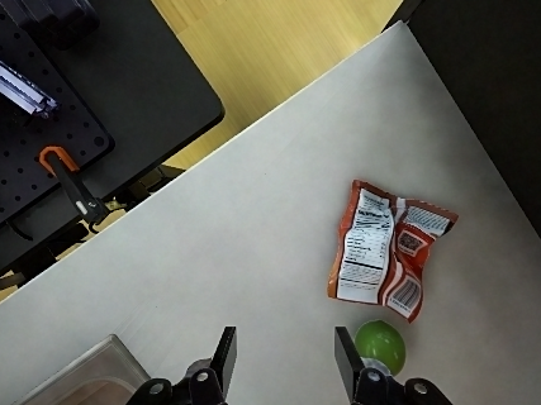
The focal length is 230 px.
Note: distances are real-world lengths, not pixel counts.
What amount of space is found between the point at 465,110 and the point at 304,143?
0.667 ft

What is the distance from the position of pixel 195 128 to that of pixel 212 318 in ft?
0.825

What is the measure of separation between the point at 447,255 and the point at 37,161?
542mm

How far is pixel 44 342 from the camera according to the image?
30.4cm

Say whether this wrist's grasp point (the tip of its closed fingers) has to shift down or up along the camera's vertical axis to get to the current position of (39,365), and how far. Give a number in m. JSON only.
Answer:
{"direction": "down", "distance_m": 0.115}

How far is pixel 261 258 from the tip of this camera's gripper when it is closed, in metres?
0.140

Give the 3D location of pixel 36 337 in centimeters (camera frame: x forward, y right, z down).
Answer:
(30.4, -29.1, 16.9)

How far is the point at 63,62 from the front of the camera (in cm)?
31.2

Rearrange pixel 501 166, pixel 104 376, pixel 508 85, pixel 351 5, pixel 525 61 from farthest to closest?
pixel 351 5 → pixel 104 376 → pixel 501 166 → pixel 508 85 → pixel 525 61

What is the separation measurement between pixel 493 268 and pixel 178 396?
0.387 metres

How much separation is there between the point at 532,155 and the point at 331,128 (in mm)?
217

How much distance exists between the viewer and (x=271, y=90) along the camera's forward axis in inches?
44.21

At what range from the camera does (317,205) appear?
292 millimetres

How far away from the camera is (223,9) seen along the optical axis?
1105mm

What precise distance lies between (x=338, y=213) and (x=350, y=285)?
0.087 metres

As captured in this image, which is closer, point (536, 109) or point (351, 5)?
point (536, 109)

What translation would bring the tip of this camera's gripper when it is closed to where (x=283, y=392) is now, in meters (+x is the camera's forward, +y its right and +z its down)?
(0.147, 0.008, 0.162)

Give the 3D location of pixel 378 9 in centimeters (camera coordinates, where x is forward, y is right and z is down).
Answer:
(109.6, 52.4, -93.0)

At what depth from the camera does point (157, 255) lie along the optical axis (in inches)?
11.69

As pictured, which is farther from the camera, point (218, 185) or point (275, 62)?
point (275, 62)

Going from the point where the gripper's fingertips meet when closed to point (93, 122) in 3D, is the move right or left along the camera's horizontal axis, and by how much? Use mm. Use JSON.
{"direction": "left", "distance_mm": 234}

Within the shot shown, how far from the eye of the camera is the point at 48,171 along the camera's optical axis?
31.1 centimetres

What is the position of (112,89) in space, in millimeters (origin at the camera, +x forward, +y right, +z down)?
(315, -206, -149)

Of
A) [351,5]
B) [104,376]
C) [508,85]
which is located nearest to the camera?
[508,85]

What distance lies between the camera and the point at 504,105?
0.235 m

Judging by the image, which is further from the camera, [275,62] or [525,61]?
[275,62]

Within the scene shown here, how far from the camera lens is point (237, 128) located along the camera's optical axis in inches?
44.68
